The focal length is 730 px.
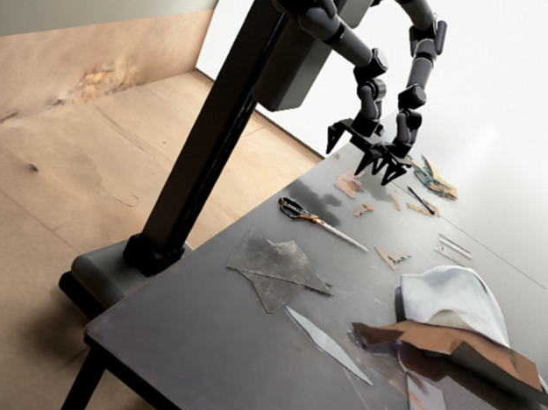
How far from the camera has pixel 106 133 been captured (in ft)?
11.15

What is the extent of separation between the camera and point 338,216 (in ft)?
6.35

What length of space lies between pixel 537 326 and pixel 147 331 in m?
1.18

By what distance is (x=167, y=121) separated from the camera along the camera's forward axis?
3.77 m

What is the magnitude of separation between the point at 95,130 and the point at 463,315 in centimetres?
223.3

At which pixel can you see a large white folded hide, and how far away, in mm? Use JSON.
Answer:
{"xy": [450, 306], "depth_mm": 1636}

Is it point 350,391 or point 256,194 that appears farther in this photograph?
point 256,194

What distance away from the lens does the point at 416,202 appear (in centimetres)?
225.6

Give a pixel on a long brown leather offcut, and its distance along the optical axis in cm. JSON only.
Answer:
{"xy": [432, 333], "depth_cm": 154.2}

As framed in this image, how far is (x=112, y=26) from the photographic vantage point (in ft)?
11.21

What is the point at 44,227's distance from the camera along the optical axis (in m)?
2.68

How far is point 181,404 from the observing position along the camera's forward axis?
1168mm

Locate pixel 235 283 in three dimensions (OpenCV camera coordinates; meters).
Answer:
(-0.079, 0.160, 1.490)

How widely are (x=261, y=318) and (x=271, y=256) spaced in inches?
8.32

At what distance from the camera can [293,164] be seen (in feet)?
13.36

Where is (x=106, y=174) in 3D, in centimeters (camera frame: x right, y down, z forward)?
(-71.6, -12.9, 313.6)

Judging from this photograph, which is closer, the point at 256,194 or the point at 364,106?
the point at 364,106

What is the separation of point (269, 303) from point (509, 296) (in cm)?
87.1

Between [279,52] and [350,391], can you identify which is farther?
[279,52]

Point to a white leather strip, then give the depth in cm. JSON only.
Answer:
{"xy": [320, 342], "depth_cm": 146.1}
